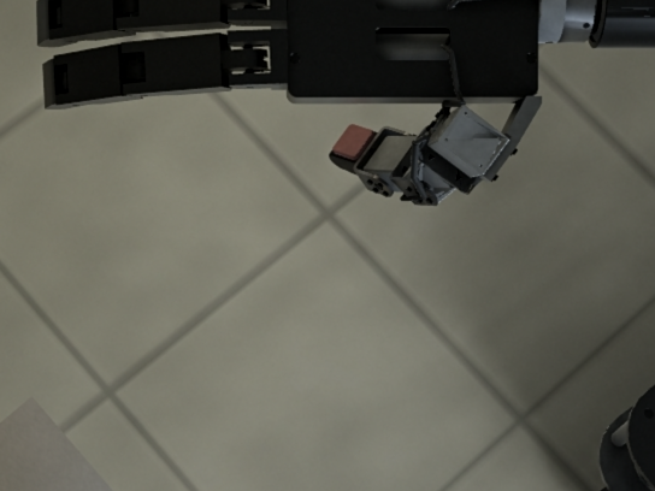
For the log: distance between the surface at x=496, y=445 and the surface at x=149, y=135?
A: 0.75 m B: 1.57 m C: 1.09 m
A
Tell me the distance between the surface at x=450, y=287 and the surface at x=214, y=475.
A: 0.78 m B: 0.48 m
B
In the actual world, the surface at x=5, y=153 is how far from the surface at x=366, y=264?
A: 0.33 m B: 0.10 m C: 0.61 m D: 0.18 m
C
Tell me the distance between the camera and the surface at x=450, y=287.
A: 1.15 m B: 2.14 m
B
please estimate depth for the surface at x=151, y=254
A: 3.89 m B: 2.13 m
B
